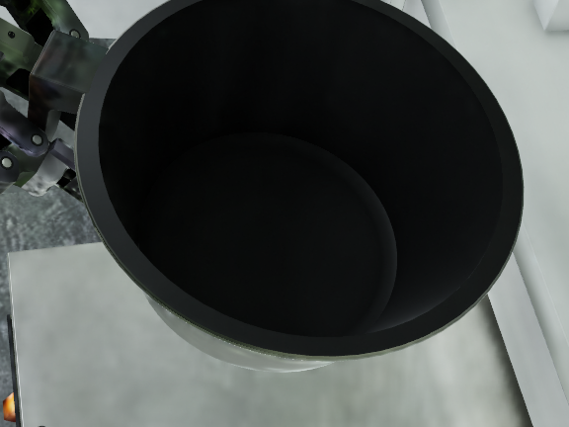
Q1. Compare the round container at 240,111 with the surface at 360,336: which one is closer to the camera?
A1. the surface at 360,336

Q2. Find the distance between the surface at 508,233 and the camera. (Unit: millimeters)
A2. 469 mm

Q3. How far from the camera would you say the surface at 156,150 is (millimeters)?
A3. 532 mm

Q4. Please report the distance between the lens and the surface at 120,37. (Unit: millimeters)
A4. 486 mm

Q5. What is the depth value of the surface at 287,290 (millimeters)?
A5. 530 mm

